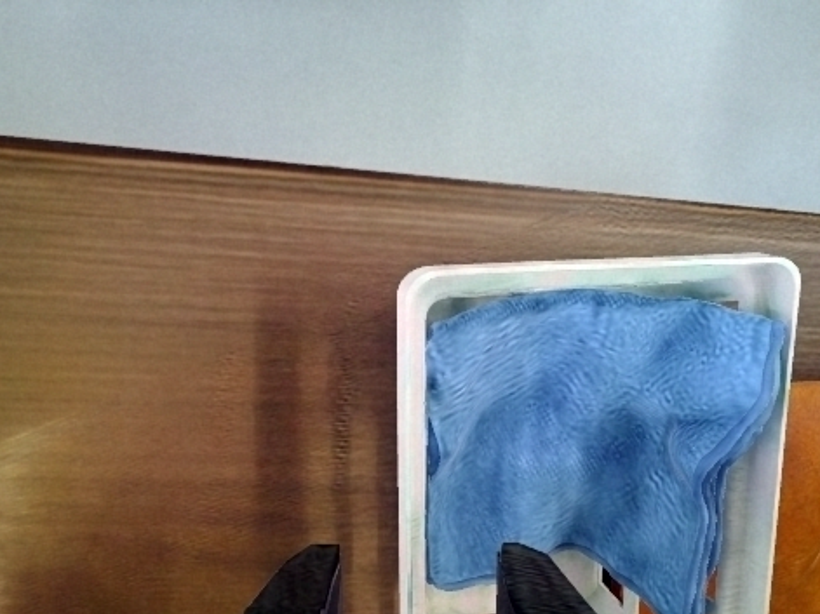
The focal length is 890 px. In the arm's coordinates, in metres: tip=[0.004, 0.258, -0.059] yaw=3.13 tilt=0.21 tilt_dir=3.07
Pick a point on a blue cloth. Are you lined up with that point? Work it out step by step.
Blue cloth: pixel (598, 477)
Where the gripper would land: (405, 561)
Error right in the image ≈ 0.068 m
Error up in the image ≈ -0.001 m
Image right, in the arm's axes = (cos(yaw), sin(yaw)) = (cos(3.13), sin(3.13)) = (-1.000, 0.012)
Image up, in the arm's axes = (-sin(yaw), cos(yaw)) = (-0.012, -1.000)
Move = error right × image right + error up × image up = 0.068 × (-1.000, 0.012) + (-0.001) × (-0.012, -1.000) = (-0.068, 0.002) m
Goal = tip + move = (0.004, 0.258) + (-0.068, 0.002) = (-0.064, 0.260) m
Distance to move = √((-0.068)² + 0.002²) = 0.068 m
Lined up (within 0.02 m)? 0.068 ≥ 0.02, so no
